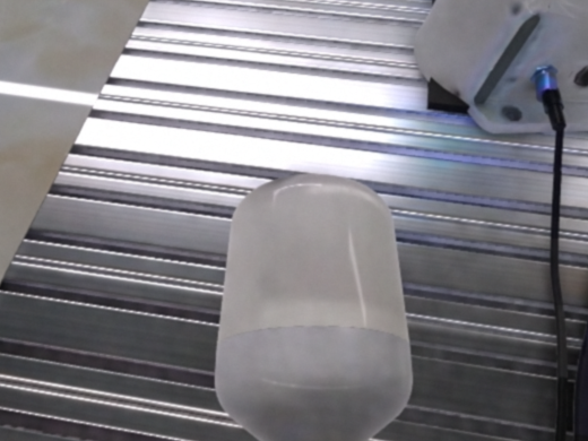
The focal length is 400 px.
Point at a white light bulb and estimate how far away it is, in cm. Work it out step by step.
Pixel: (292, 325)
Edges: (214, 370), (411, 370)
Size in pixels = 411 - 214 = 197 px
Actual size ≈ 8.8 cm
Depth = focal length × actual size / size in pixels = 400 × 8.8 / 197 = 17.9 cm
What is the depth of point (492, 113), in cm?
32.4
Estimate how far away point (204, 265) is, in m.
0.292
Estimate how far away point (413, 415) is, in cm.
24.7
